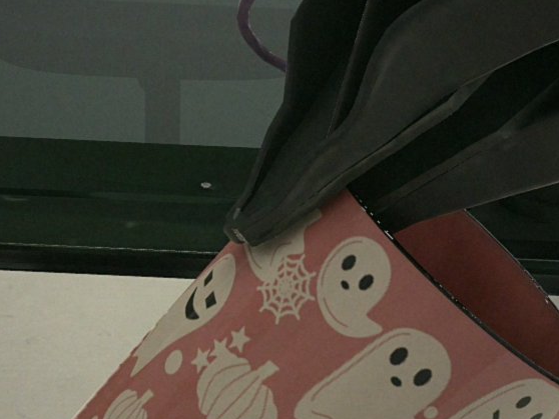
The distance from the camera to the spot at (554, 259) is 77.3cm.
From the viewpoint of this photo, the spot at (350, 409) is 31.1cm away.
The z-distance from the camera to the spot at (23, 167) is 83.3cm.
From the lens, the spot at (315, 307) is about 31.3cm away.
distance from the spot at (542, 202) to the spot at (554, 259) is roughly 3.4cm
